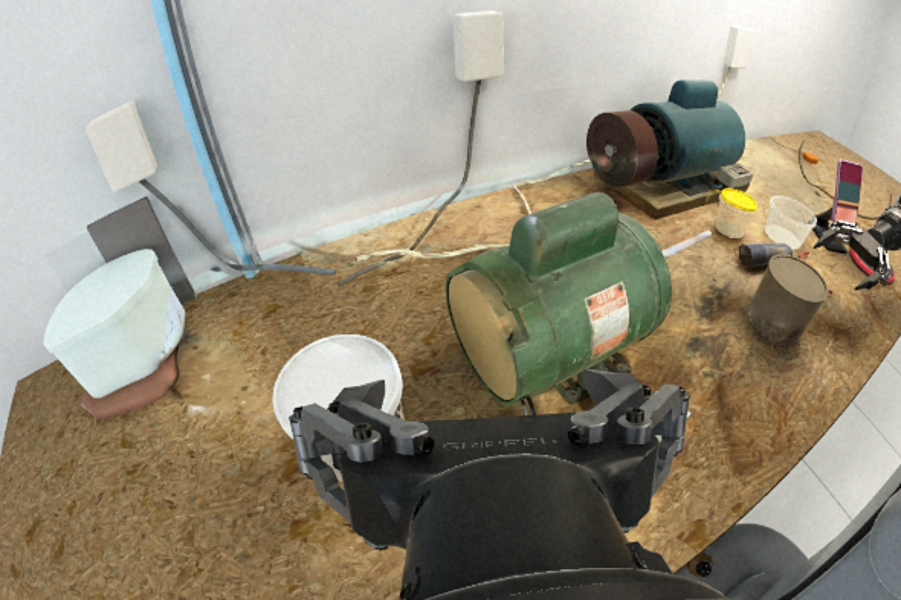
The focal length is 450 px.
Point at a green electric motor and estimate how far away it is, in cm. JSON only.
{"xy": [594, 287], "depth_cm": 43.4}
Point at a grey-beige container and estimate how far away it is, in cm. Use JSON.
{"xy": [791, 283], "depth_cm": 52.6}
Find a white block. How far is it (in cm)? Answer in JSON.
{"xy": [90, 325], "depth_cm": 44.4}
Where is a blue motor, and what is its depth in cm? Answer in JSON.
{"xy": [709, 135], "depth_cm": 72.7}
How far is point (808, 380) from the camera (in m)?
0.520
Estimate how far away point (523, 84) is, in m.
0.719
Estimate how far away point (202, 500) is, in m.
0.435
